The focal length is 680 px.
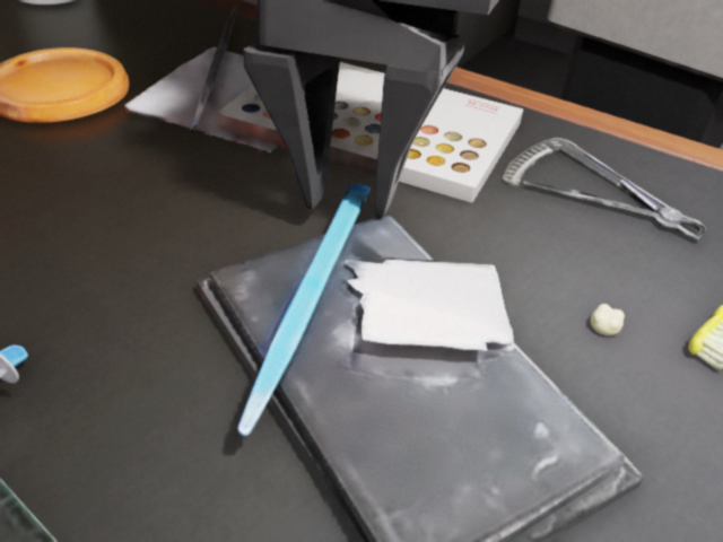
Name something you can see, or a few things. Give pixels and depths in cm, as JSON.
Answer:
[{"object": "thin dark rod", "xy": [215, 66], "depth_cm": 42.4}, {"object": "blue plastic spatula", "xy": [315, 272], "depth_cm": 27.3}, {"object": "metal caliper", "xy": [668, 213], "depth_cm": 33.1}]

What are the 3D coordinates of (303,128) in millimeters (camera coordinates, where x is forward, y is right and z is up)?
(275, -24, 58)

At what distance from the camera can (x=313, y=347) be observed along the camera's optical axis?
24.7cm

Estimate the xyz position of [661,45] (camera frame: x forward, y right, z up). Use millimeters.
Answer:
(496, 220, 165)

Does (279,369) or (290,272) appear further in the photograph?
(290,272)

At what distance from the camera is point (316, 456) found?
0.22 meters

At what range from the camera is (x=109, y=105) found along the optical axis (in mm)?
395

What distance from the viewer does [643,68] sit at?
20.85 inches

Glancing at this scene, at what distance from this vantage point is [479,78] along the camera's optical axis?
0.45m

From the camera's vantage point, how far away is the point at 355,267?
0.28 metres

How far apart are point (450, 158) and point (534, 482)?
190mm

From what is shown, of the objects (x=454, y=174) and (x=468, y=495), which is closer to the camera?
(x=468, y=495)

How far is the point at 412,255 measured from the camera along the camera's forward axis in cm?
28.8

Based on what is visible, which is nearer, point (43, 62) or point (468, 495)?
point (468, 495)

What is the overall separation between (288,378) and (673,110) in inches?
16.98

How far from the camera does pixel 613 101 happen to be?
55.9 centimetres

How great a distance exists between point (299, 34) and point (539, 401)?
0.16 metres
